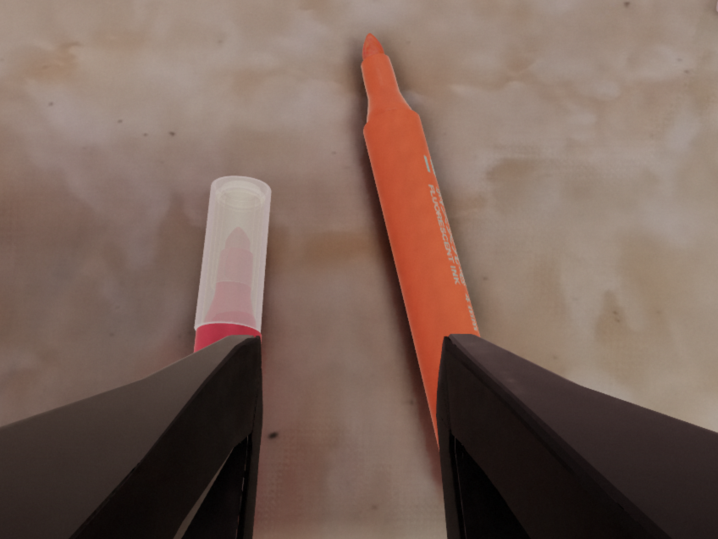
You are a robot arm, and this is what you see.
How far into the scene is the spot at pixel (x=215, y=69), counting from the camera, in centimeters? Answer: About 20.7 cm.
How far into the scene is the pen cap at pixel (x=238, y=249), counting from the camera, in centimeters? Answer: About 17.1 cm.
How far into the scene is the spot at pixel (x=432, y=375), counting from the camera, in centimeters? Answer: About 16.5 cm.
How far into the scene is the spot at pixel (x=427, y=494), counting from the camera, in centimeters? Answer: About 16.8 cm.
How far into the scene is the spot at pixel (x=343, y=381), counting from the camera, in centimeters? Answer: About 17.7 cm.
